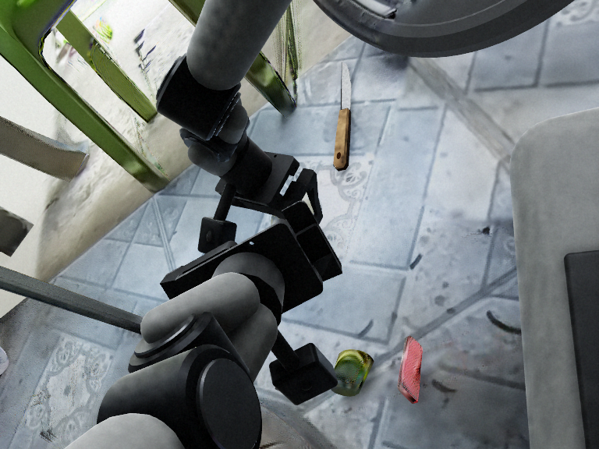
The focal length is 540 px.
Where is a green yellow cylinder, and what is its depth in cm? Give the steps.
Position in the image: (346, 371)
Edges: (343, 395), (359, 350)
Size in the image = √((359 - 343)² + (395 - 350)²) = 48 px
Actual size ≈ 5.4 cm
Distance from the camera = focal length · actual size / size in the image = 540 · 5.4 / 48 = 60.8 cm
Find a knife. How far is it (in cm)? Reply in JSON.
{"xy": [344, 160], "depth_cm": 76.0}
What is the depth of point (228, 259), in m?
0.405
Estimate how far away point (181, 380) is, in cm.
24.3
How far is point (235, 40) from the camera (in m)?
0.425
